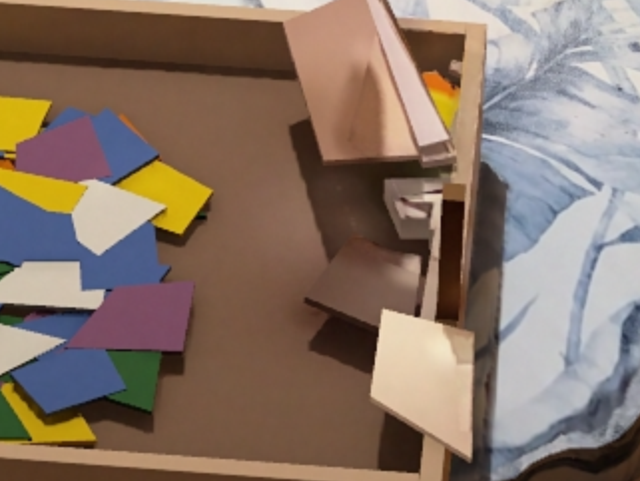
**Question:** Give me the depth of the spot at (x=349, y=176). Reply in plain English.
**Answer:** Maybe 2.54 m.

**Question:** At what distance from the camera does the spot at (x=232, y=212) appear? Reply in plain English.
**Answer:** It's about 2.52 m away.

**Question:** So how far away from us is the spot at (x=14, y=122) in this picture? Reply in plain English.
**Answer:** The depth is 2.55 m.

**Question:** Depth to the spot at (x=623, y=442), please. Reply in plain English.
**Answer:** Maybe 2.54 m.

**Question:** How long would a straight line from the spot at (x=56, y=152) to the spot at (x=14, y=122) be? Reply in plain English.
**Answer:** It comes to 0.03 m.

